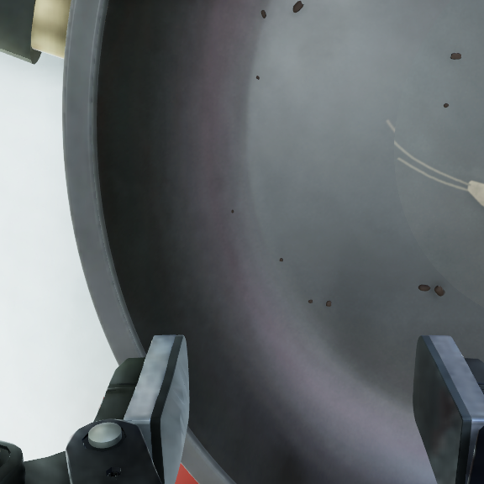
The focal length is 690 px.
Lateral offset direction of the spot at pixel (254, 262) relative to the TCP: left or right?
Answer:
left
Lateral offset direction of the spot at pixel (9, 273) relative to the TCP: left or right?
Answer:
left
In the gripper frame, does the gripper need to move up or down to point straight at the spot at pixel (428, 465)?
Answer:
down
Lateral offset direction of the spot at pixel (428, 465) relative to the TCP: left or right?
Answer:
right
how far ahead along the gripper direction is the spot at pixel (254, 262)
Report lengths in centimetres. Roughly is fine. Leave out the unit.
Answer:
7
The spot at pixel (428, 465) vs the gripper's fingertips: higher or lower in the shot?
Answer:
lower
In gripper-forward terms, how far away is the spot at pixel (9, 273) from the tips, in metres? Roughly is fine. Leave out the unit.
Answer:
0.08
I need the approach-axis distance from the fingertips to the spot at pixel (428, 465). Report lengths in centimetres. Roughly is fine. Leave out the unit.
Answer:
7
